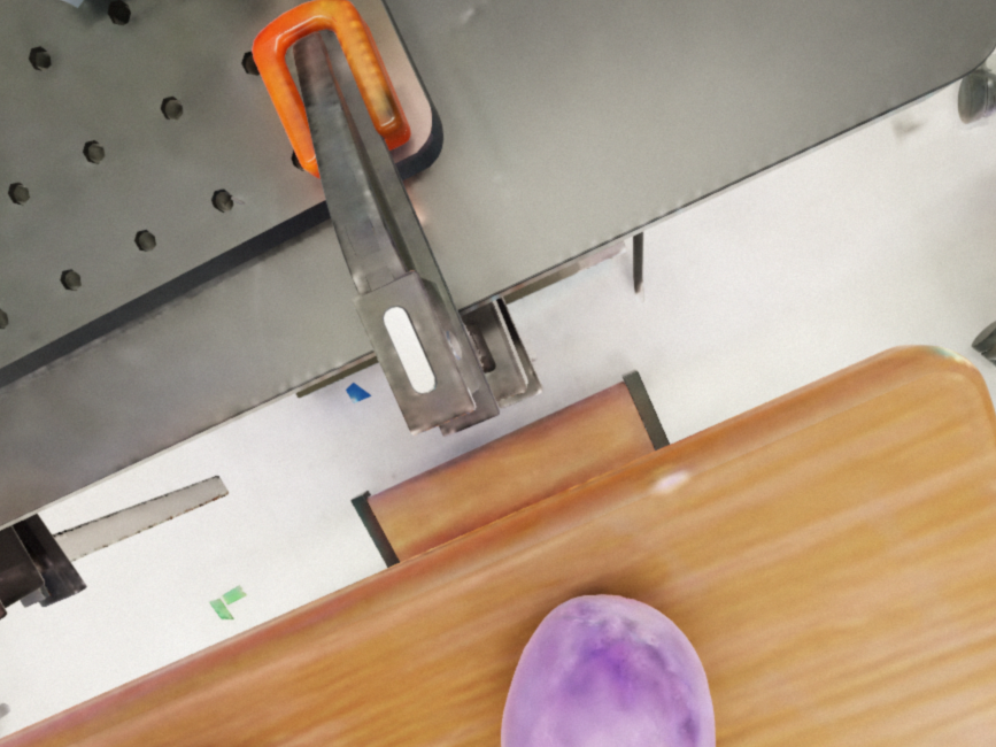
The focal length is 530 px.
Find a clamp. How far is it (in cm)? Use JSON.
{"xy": [429, 376], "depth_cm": 11.6}
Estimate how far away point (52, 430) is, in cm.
17.0
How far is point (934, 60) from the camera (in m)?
0.15
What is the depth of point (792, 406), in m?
0.16
